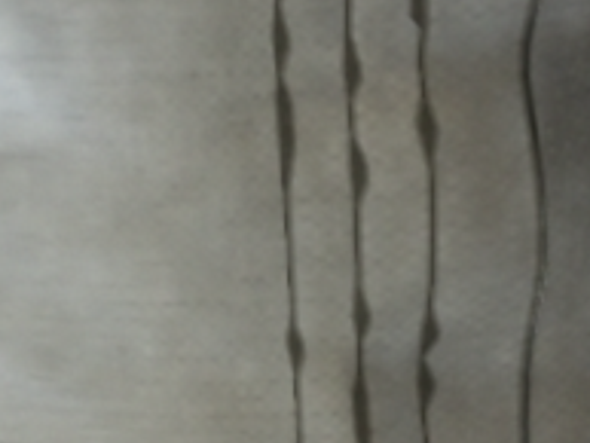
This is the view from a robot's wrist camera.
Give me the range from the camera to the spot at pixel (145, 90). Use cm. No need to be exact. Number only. 14
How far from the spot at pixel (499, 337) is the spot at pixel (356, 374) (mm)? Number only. 10
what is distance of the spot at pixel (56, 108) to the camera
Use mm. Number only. 139
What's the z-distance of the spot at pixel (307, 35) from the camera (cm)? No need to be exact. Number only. 14
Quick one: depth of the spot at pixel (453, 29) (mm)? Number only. 138
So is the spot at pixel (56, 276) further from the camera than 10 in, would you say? nope
